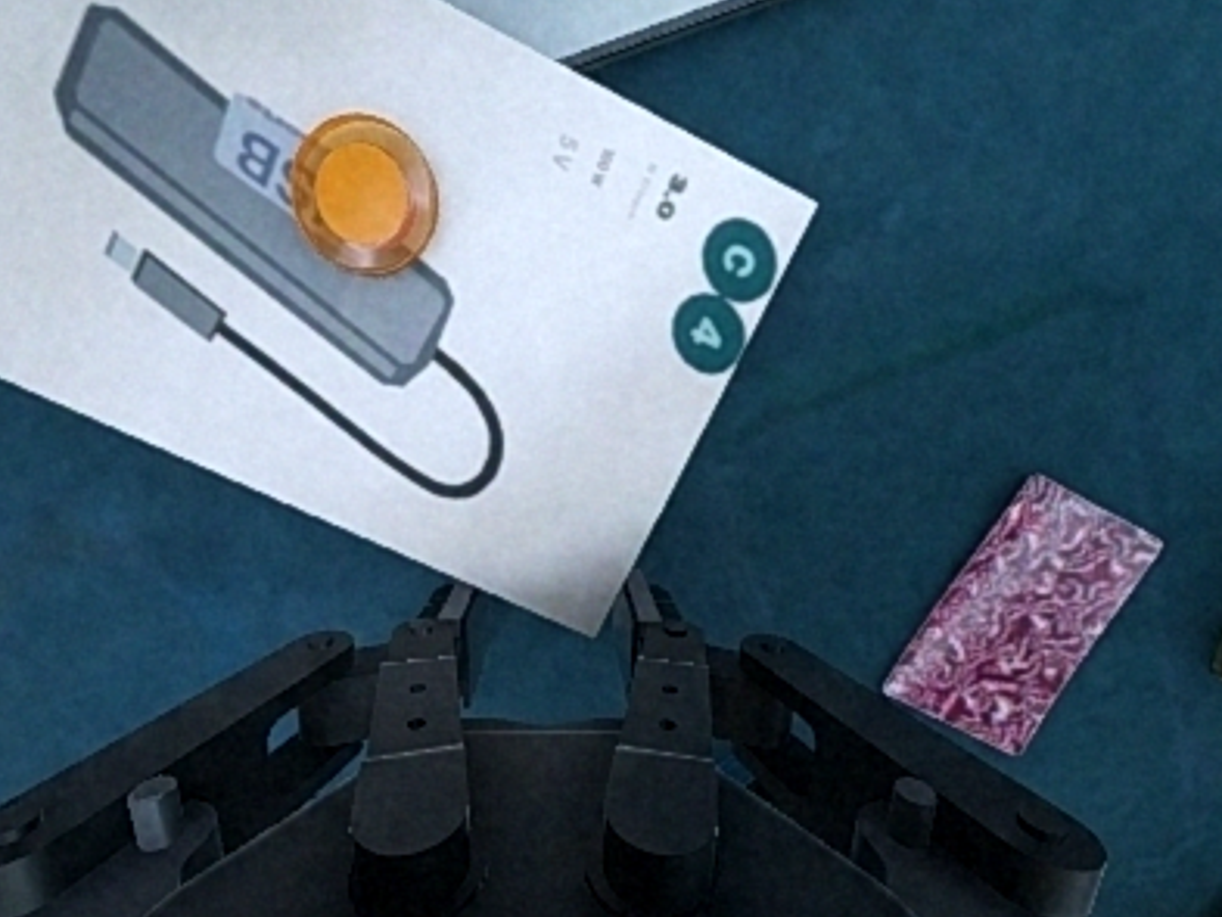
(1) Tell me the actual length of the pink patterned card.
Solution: approx. 88 millimetres
